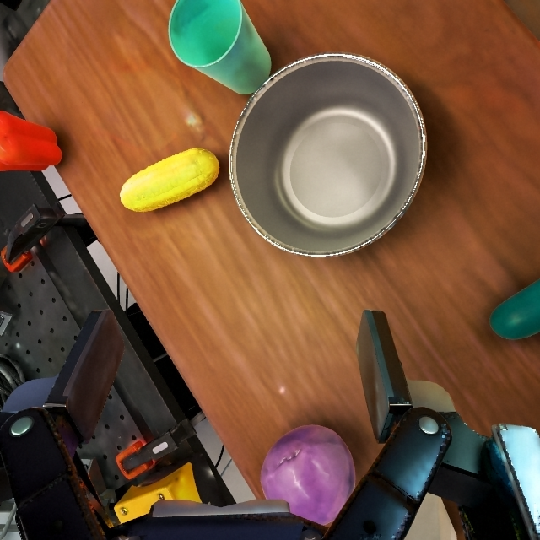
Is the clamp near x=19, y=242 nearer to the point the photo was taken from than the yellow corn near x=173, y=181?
No
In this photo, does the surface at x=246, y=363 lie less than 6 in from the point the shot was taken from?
No
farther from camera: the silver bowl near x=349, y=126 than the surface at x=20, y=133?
No
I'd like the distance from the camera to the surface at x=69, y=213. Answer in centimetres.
Depth: 136.2 cm.
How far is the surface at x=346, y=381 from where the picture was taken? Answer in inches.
About 11.1 in from the camera.
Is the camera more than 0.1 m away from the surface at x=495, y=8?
Yes
